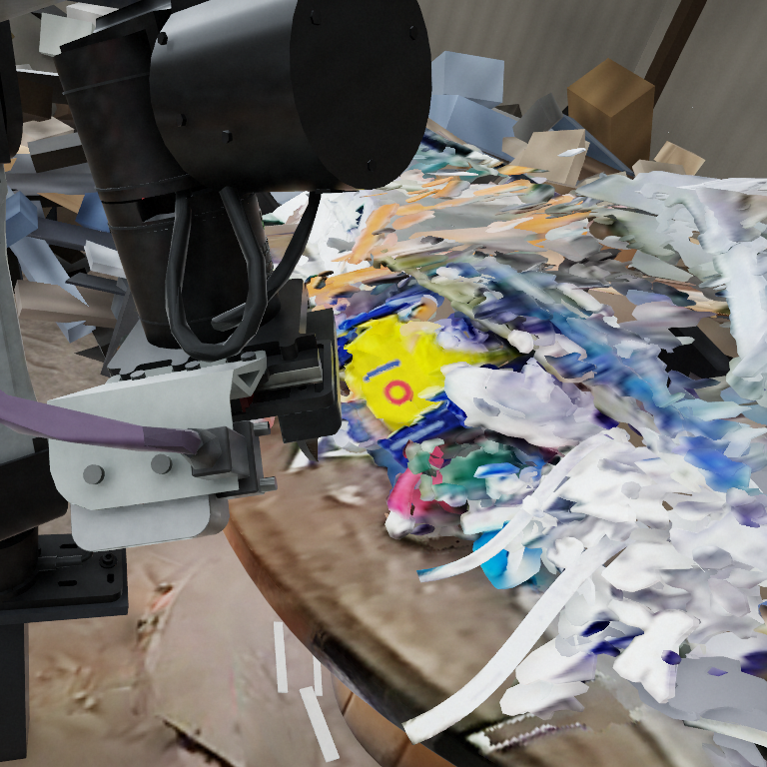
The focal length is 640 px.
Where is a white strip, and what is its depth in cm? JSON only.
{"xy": [312, 709], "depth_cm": 79.4}
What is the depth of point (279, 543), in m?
0.395
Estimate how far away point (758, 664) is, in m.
0.355
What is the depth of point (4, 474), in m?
0.436
